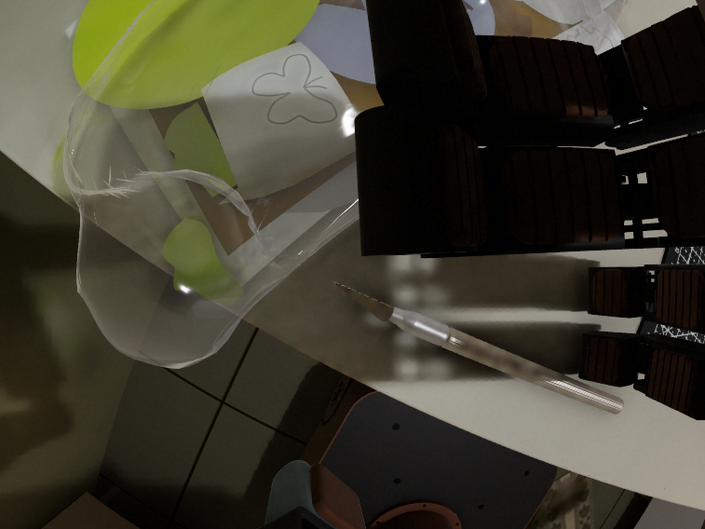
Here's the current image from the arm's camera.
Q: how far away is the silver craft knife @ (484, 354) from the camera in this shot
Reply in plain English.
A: Measured from the camera, the silver craft knife @ (484, 354) is 125 millimetres away.
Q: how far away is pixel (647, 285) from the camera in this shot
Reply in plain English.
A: Measured from the camera, pixel (647, 285) is 105 millimetres away.
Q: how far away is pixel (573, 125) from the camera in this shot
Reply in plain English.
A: Measured from the camera, pixel (573, 125) is 60 millimetres away.
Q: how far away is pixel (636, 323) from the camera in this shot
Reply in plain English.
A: Measured from the camera, pixel (636, 323) is 139 millimetres away.
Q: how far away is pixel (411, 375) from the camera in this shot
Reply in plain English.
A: Measured from the camera, pixel (411, 375) is 132 millimetres away.
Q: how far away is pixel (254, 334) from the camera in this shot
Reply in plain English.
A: Measured from the camera, pixel (254, 334) is 842 millimetres away.
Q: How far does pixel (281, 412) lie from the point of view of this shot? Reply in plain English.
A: The camera sees pixel (281, 412) at a depth of 834 millimetres.
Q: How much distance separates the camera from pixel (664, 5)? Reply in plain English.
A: In camera coordinates, pixel (664, 5) has a depth of 159 millimetres.
